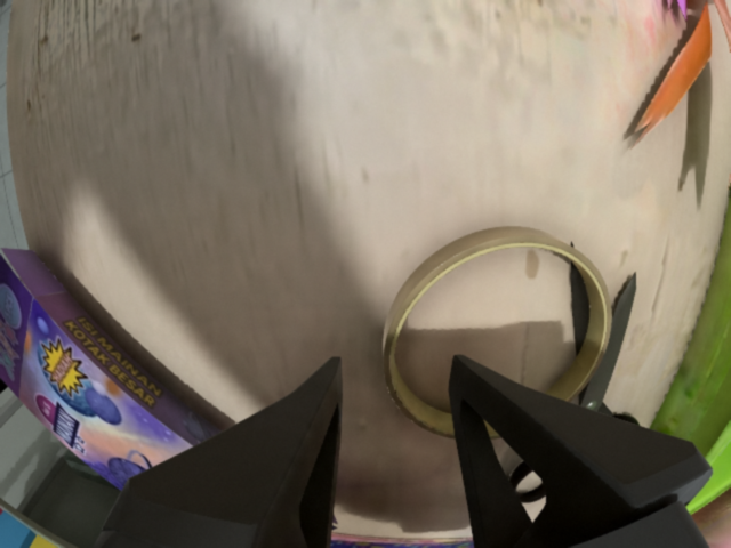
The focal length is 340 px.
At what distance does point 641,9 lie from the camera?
7.2cm

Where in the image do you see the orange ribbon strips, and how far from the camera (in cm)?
(653,115), 7.8 cm

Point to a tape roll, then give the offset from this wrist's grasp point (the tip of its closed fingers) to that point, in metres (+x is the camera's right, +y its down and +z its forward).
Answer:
[436, 424], offset (0.019, 0.029, 0.022)

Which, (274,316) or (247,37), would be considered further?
(274,316)

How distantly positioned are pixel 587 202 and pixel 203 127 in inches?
5.29

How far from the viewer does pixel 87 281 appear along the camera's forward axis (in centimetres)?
11.7

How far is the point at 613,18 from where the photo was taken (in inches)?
2.99

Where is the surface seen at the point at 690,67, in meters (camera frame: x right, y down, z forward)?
(0.115, -0.073, 0.065)

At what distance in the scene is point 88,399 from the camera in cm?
10.8

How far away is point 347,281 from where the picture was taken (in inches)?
4.53

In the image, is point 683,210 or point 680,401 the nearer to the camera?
point 683,210

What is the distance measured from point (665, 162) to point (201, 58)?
0.577 ft

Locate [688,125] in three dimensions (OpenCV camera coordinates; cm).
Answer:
(13.5, -6.2, 8.7)

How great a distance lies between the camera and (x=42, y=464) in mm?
754

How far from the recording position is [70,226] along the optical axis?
108 mm

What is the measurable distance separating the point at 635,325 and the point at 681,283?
34mm

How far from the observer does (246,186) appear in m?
0.104

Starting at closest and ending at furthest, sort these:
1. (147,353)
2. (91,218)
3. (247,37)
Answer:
(247,37), (91,218), (147,353)

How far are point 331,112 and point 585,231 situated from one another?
3.82 inches
